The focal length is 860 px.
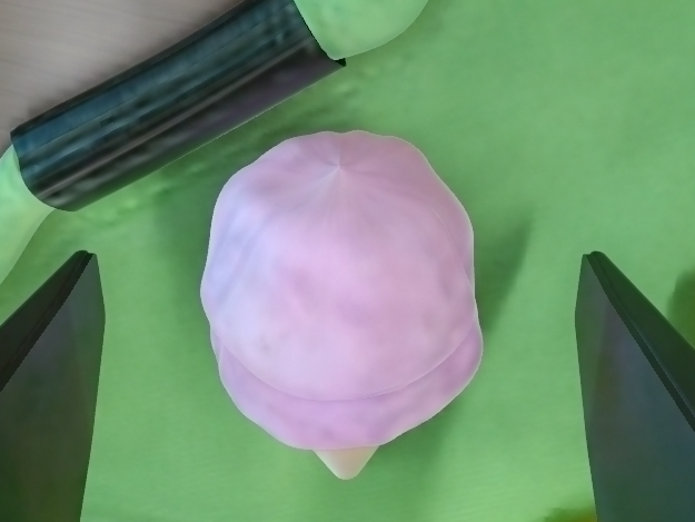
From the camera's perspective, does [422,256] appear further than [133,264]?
No

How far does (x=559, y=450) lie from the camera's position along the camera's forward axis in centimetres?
17.5

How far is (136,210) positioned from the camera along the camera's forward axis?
5.51 inches

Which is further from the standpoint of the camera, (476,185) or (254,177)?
(476,185)

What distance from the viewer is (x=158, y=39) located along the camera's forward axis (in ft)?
0.408

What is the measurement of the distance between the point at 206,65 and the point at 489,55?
0.040 meters

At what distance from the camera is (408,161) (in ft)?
0.345

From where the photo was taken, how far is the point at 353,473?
0.544ft

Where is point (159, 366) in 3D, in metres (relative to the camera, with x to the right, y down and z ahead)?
(-0.035, 0.020, 0.161)

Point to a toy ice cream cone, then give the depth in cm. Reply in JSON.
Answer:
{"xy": [310, 343], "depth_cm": 10.2}

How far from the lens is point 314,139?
107mm

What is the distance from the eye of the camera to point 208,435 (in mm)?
173

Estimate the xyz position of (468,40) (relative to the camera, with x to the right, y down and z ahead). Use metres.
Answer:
(0.017, -0.031, 0.122)

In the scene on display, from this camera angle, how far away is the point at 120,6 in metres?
0.121

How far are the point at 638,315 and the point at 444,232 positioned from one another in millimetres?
27

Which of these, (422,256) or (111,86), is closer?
(422,256)
